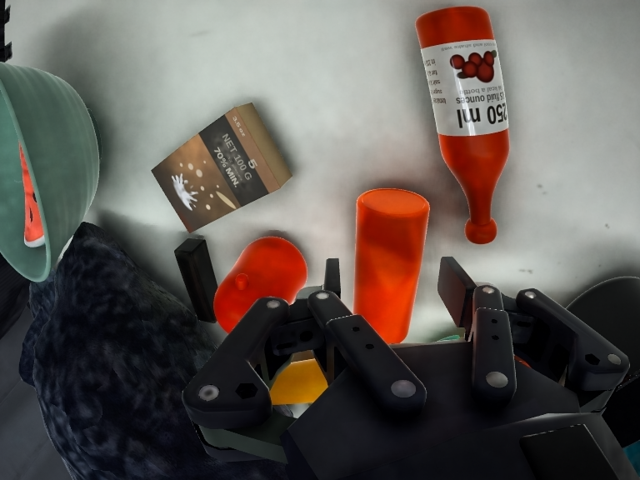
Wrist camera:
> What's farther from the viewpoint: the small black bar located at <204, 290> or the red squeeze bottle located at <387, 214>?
the small black bar
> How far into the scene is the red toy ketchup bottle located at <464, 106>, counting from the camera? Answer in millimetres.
approximately 108 mm
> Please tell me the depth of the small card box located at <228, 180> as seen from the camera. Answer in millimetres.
approximately 166 mm
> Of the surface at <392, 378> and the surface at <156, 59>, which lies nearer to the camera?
the surface at <392, 378>
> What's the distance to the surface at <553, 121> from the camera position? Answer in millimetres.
approximately 124 mm
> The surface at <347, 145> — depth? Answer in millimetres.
approximately 161 mm
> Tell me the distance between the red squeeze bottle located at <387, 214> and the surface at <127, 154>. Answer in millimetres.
approximately 188 mm
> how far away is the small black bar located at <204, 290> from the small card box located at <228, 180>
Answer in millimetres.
approximately 93 mm
